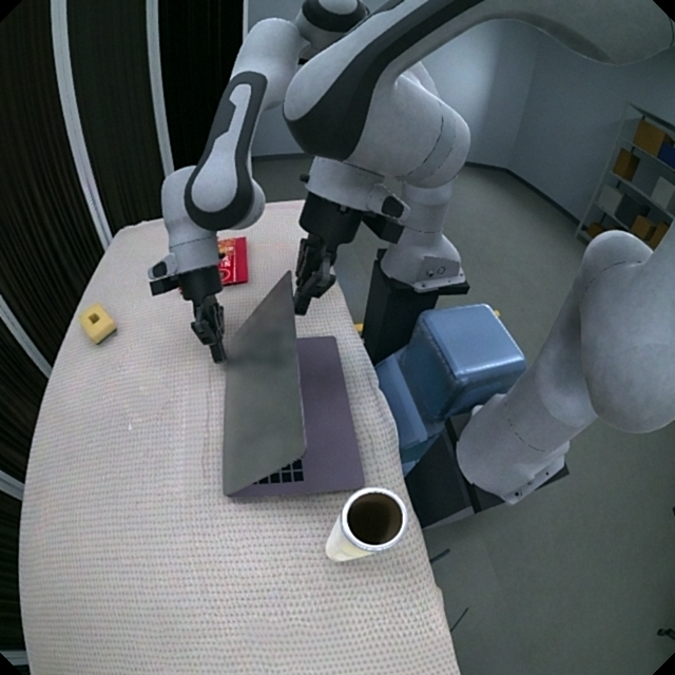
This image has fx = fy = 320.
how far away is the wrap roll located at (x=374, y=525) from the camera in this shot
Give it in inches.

8.6

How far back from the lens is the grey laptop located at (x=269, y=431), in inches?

14.2

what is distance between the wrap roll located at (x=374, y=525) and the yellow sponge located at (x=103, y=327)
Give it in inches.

26.5

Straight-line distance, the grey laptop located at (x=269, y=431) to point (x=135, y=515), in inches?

11.3

